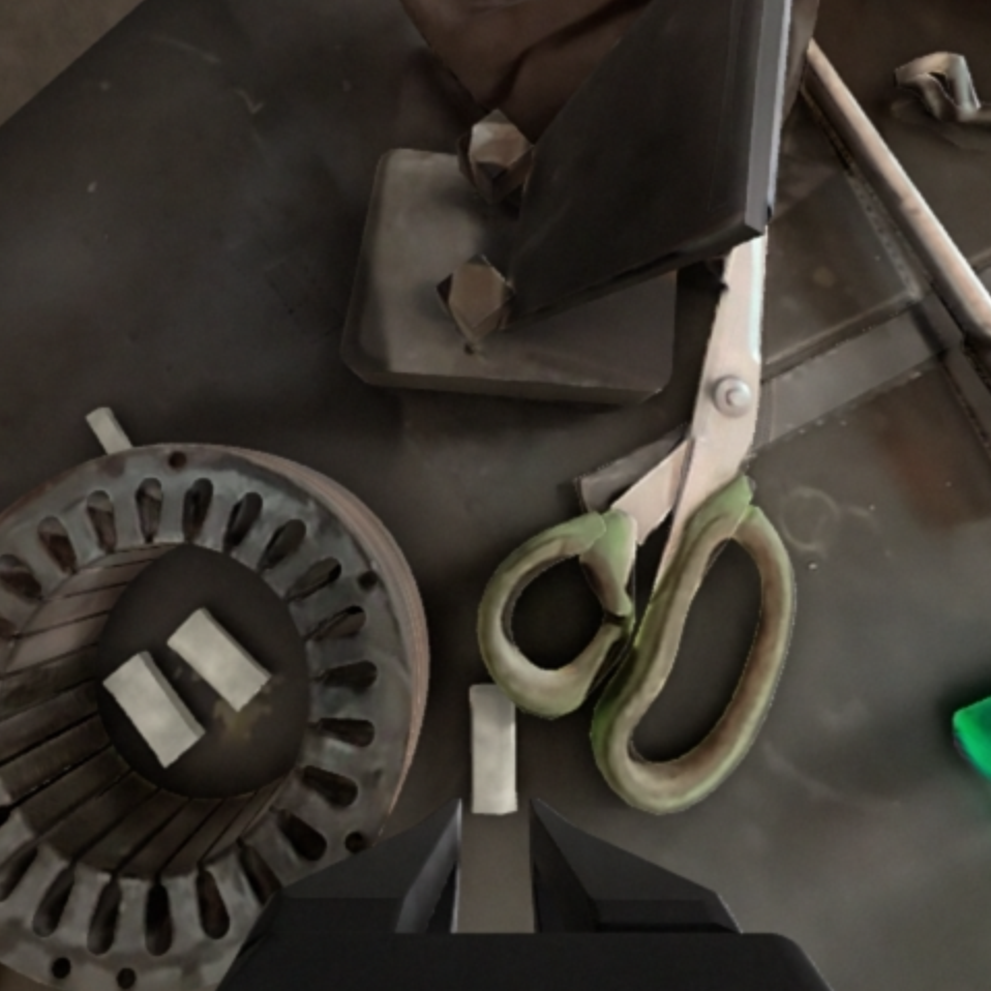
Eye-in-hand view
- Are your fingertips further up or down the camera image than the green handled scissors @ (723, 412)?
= down
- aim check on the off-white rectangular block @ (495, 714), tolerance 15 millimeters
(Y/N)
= N
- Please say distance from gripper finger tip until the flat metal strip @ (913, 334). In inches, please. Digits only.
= 7.9
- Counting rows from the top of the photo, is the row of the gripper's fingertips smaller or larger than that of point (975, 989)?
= smaller
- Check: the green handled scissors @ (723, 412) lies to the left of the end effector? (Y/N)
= N
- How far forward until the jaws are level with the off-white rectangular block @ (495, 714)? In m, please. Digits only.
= 0.007
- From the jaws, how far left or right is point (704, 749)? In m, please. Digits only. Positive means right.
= 0.061
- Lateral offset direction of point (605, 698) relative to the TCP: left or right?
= right
